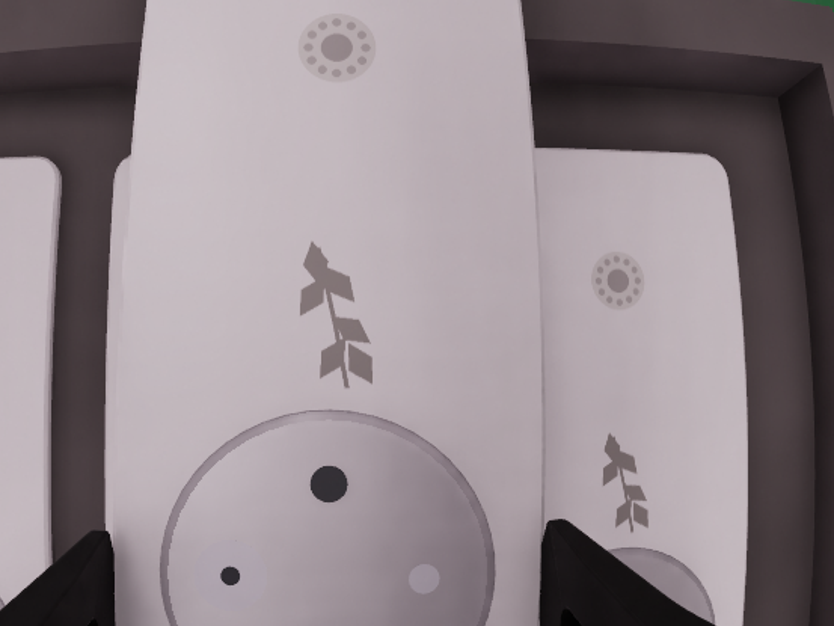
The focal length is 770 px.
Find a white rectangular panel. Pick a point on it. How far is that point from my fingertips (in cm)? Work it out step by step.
Where the fingertips would meet: at (327, 559), depth ~ 11.9 cm
White rectangular panel: at (383, 516), depth ~ 11.7 cm
Ahead = object depth - fingertip depth = 11.7 - 11.9 = -0.2 cm
Right of the fingertips ~ 0.9 cm
Down from the fingertips ~ -0.8 cm
Straight-line distance = sqrt(ahead**2 + right**2 + down**2) = sqrt((-0.2)**2 + 0.9**2 + (-0.8)**2) = 1.2 cm
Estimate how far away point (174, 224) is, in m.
0.13
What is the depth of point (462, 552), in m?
0.12
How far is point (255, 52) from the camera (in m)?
0.14
